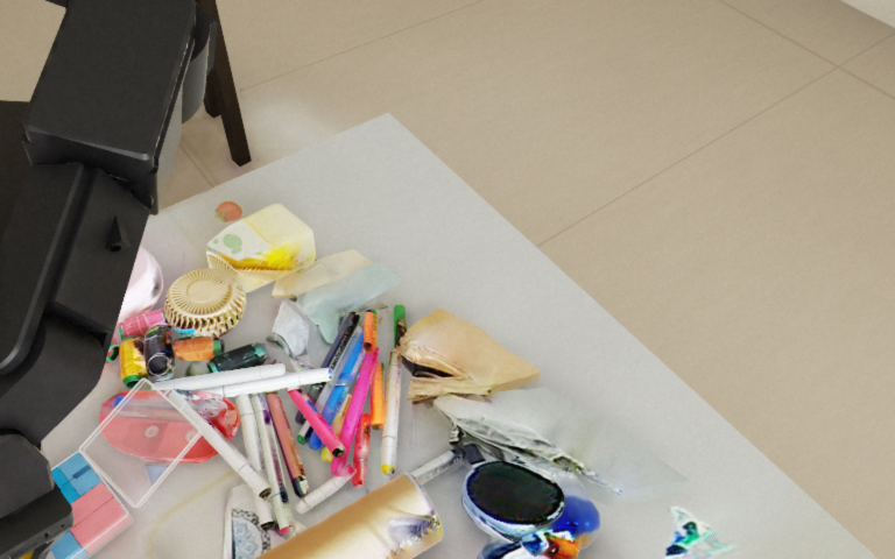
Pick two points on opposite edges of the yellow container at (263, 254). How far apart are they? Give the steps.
True size: about 7.8 cm
Opposite edges: (245, 217), (276, 280)
Apparent size = sqrt((276 - 245)^2 + (280 - 217)^2) = 70 px
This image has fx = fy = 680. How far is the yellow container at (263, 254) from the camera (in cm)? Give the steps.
Depth = focal length * true size / apparent size = 680 * 7.8 / 70 = 75.8 cm
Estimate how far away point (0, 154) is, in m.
1.123
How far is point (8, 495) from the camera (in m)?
0.454
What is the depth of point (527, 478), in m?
0.589
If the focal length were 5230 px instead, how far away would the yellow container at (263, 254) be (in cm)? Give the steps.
Depth = focal length * true size / apparent size = 5230 * 7.8 / 70 = 582.8 cm
